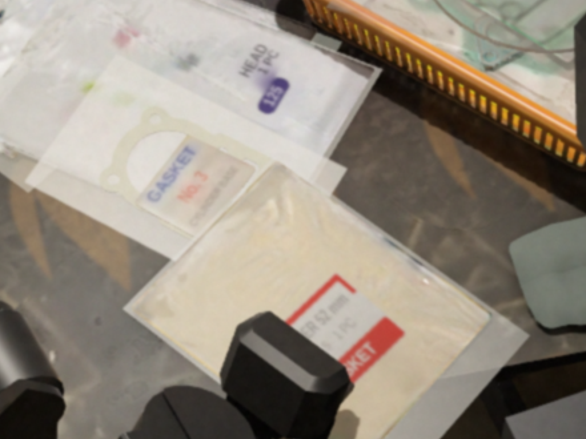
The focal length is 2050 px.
Operator: If I'm looking through this camera, how far away is the white gasket packet @ <318, 81>?
Robot: 127 cm
Operator: I'd like the distance from the camera to the point at <466, 141>.
Robot: 126 cm
Operator: What's the z-distance of the orange basket @ <416, 49> from the camera?
Robot: 122 cm
